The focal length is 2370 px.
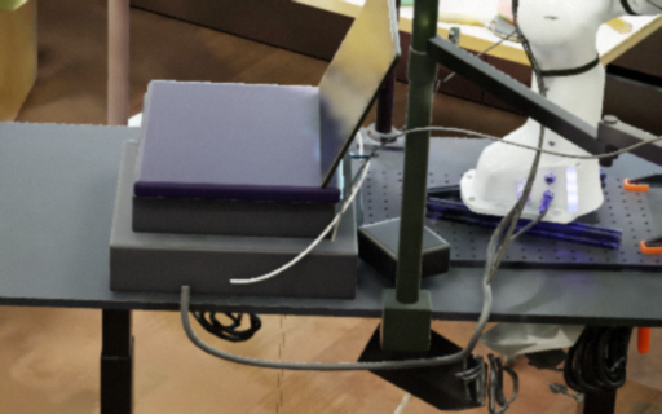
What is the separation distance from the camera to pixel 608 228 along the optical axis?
11.908 ft

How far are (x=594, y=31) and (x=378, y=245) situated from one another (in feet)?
1.477

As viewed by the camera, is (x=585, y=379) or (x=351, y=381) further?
(x=351, y=381)

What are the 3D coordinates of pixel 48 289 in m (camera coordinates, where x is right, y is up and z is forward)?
(-0.414, -0.120, 3.466)

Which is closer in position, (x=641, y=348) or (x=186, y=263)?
(x=186, y=263)

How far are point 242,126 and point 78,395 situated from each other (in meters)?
1.332

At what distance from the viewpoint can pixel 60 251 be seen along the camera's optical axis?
11.717 feet

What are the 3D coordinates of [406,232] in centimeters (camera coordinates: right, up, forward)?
(10.8, -3.6, 338.9)

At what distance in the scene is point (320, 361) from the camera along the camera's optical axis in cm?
493.8

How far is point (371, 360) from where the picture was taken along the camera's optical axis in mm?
3557

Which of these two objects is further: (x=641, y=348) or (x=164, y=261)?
(x=641, y=348)

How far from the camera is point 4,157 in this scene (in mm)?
3855

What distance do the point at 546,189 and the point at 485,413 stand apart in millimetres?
1233

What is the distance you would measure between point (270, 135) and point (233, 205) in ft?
0.573

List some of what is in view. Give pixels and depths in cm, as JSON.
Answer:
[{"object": "laptop", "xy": [221, 136], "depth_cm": 355.6}]

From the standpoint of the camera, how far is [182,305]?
11.281 ft

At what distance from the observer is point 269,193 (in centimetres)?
341.2

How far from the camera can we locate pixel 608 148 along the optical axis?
2.961 metres
